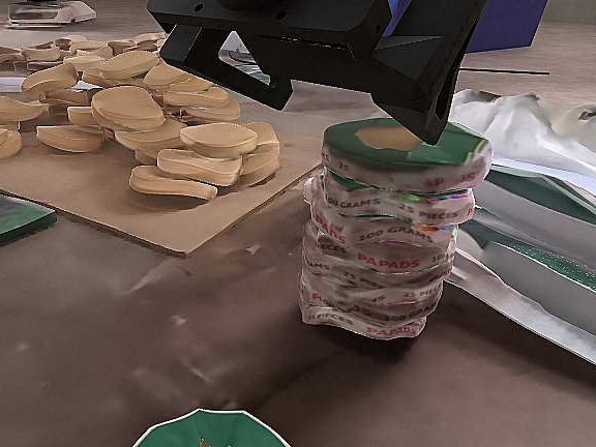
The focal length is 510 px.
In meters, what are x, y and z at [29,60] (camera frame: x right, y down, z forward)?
(-0.654, -0.397, 1.197)

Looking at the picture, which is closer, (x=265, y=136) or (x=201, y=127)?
(x=201, y=127)

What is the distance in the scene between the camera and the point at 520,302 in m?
0.37

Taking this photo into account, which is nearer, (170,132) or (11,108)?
(170,132)

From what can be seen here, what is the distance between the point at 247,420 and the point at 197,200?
12.40 inches

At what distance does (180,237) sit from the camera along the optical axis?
0.47 metres

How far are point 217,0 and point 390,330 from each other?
0.22 m

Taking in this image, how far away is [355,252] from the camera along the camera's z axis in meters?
0.30

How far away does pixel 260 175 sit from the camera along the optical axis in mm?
572

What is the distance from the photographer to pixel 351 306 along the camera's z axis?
312 millimetres

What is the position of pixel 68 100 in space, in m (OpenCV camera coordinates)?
(-0.355, -0.190, 0.764)

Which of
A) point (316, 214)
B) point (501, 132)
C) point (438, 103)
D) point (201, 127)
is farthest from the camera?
point (501, 132)

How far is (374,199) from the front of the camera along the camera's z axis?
28.3cm

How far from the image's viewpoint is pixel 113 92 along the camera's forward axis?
672 mm

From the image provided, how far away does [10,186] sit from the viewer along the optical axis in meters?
0.55

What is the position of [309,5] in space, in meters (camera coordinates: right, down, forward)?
(0.004, -0.071, 0.166)

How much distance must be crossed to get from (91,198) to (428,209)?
0.39 meters

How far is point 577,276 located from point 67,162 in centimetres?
55.6

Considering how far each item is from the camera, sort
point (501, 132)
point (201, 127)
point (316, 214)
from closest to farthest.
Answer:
point (316, 214) → point (201, 127) → point (501, 132)

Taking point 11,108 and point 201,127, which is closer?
point 201,127

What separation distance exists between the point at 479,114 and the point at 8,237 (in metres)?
0.62

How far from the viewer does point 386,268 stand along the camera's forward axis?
0.991 feet

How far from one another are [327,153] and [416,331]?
0.13 m
